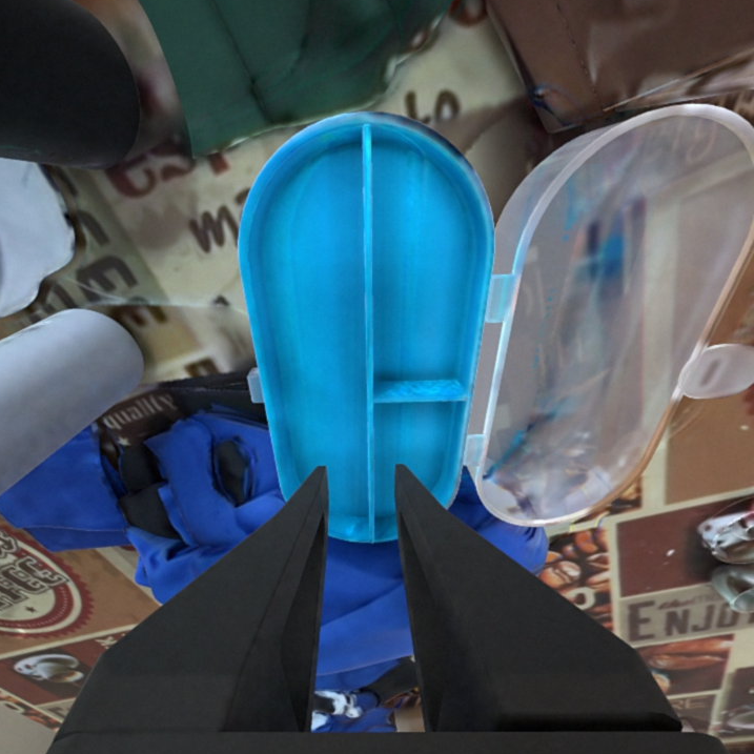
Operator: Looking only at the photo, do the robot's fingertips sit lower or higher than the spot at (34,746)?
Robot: The robot's fingertips are higher in the photo.
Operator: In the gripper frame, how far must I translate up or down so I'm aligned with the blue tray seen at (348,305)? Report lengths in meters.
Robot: It's 0.052 meters up.
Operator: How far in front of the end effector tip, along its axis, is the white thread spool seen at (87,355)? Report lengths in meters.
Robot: 0.045 meters ahead.
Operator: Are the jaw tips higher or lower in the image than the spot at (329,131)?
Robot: In the image, the jaw tips appear lower than the spot at (329,131).
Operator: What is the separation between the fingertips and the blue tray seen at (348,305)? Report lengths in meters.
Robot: 0.056 meters, roughly.
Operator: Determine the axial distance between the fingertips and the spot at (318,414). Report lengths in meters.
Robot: Approx. 0.021 meters.
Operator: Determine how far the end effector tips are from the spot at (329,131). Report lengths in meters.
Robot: Roughly 0.095 meters.
